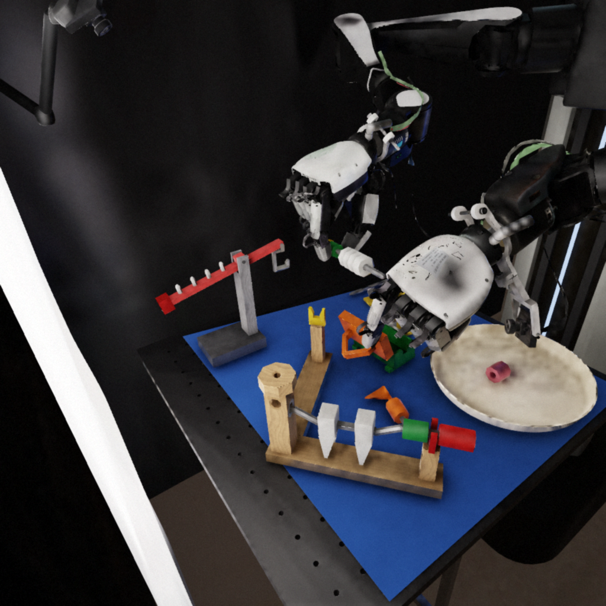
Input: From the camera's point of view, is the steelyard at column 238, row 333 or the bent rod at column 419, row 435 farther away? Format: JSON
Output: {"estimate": "steelyard"}
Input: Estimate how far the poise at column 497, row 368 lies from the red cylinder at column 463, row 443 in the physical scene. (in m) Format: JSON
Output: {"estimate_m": 0.200}
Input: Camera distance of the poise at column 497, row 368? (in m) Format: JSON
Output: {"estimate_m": 0.559}
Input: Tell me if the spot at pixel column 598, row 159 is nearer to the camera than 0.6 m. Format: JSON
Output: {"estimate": true}
